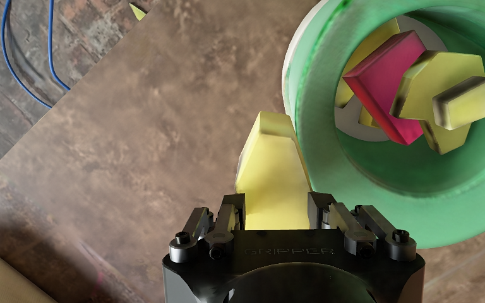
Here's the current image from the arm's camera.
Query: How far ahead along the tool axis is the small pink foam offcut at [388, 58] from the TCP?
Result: 9.8 cm.
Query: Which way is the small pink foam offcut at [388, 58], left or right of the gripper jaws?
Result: Right.
